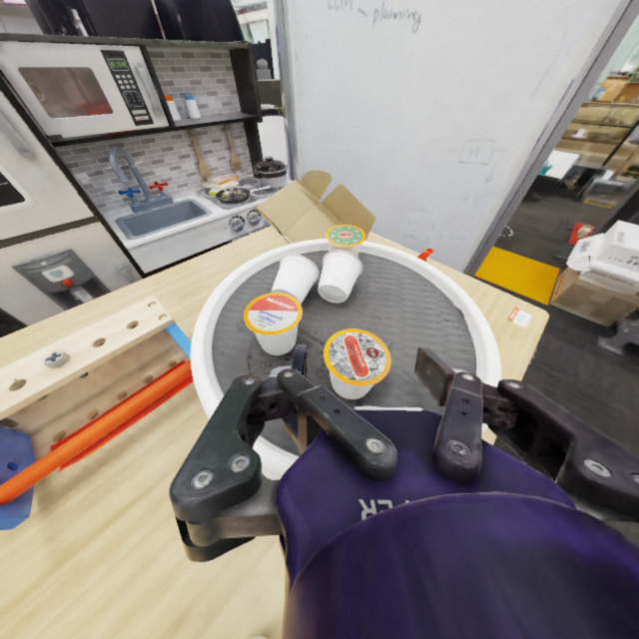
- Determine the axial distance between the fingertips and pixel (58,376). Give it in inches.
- 2.8 in
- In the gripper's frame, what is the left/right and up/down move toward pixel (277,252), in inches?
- Left by 3.6 in, up by 2.7 in
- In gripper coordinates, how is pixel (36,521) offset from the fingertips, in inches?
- Left by 14.5 in, down by 9.4 in, forward by 0.9 in
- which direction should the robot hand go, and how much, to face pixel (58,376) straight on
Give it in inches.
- Left by 13.2 in, down by 2.7 in
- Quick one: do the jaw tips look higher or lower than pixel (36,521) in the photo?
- Higher
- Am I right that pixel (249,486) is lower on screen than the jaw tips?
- Yes
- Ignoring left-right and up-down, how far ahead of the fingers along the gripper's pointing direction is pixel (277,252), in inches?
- 6.7 in
